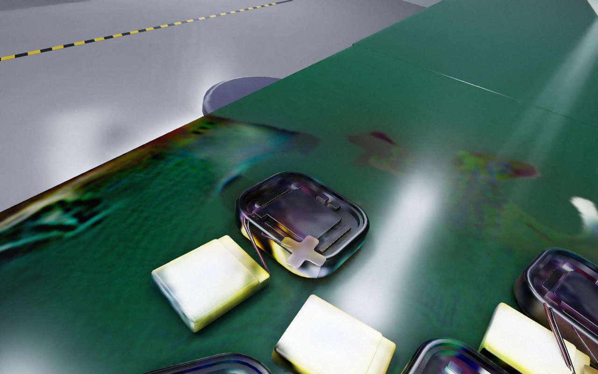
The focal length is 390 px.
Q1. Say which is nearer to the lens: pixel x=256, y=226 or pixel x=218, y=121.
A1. It's pixel x=256, y=226.

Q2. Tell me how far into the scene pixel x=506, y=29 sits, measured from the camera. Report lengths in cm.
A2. Close to 56.7 centimeters.

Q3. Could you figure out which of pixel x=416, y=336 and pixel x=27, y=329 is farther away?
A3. That would be pixel x=416, y=336.

